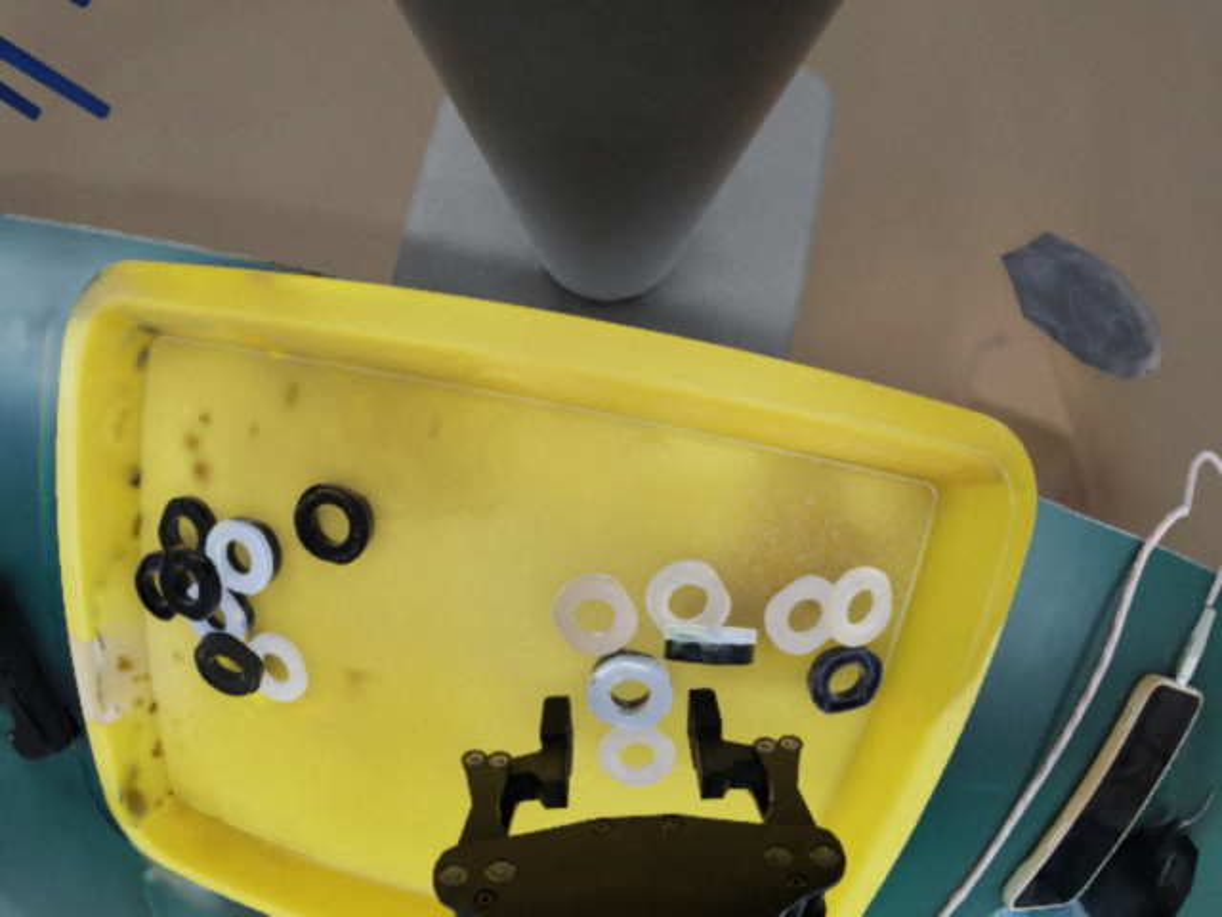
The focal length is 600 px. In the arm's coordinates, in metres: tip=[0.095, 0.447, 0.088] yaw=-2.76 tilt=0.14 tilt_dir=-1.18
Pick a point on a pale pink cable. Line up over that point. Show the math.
Pale pink cable: pixel (1127, 597)
Spot straight below the gripper: (627, 691)
Offset right in the picture ≈ 0.217 m
Offset up in the picture ≈ 0.011 m
Picture right, in the arm's axes = (cos(yaw), sin(yaw)) = (cos(-2.76), sin(-2.76)) = (-0.928, -0.372)
Picture up, in the arm's axes = (-sin(yaw), cos(yaw)) = (0.372, -0.928)
Move = offset right × picture right + offset up × picture up = 0.217 × (-0.928, -0.372) + 0.011 × (0.372, -0.928) = (-0.197, -0.091) m
New position = tip + move = (0.095, 0.447) + (-0.197, -0.091) = (-0.102, 0.356) m
Length of the move = √((-0.197)² + (-0.091)²) = 0.217 m
Lined up before moving (within 0.02 m)? 0.217 ≥ 0.02, so no
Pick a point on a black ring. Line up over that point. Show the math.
Black ring: pixel (174, 560)
Spot straight below the gripper: (627, 691)
Offset right in the picture ≈ -0.157 m
Offset up in the picture ≈ 0.051 m
Picture right, in the arm's axes = (cos(yaw), sin(yaw)) = (cos(-2.76), sin(-2.76)) = (-0.928, -0.372)
Picture up, in the arm's axes = (-sin(yaw), cos(yaw)) = (0.372, -0.928)
Move = offset right × picture right + offset up × picture up = -0.157 × (-0.928, -0.372) + 0.051 × (0.372, -0.928) = (0.165, 0.011) m
New position = tip + move = (0.095, 0.447) + (0.165, 0.011) = (0.260, 0.458) m
Length of the move = √(0.165² + 0.011²) = 0.165 m
Lined up before moving (within 0.02 m)? 0.165 ≥ 0.02, so no
